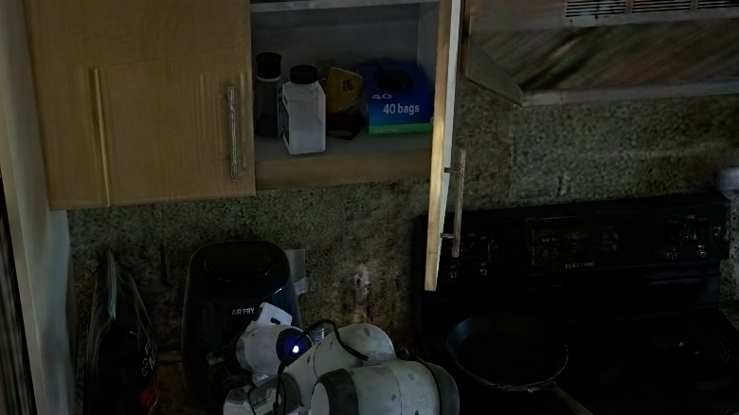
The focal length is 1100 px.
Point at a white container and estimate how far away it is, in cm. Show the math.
Pixel: (309, 108)
Endpoints: (283, 116), (325, 116)
Apparent span = 325 - 283 = 42 px
Actual span ≈ 8.9 cm
Distance from the camera = focal length * actual span / apparent span = 1100 * 8.9 / 42 = 233.1 cm
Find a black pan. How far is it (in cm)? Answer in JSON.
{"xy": [483, 343], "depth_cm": 259.3}
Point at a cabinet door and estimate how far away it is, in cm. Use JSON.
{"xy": [450, 37], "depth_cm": 169.3}
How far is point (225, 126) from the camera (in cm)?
211.9
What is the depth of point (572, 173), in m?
2.623
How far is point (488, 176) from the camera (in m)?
2.595
